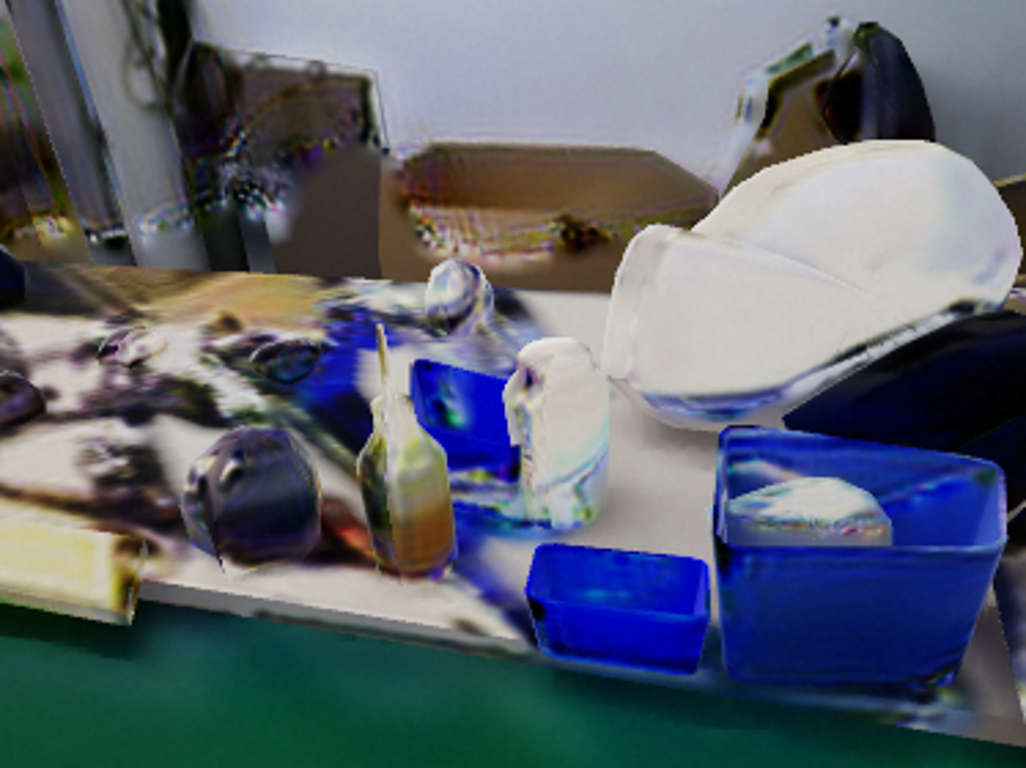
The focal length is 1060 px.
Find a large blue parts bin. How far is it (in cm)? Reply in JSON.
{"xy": [805, 599], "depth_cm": 55.1}
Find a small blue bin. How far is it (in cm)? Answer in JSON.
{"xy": [577, 607], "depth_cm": 59.2}
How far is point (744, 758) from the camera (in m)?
0.577
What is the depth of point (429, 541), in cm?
67.3
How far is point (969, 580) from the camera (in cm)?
53.2
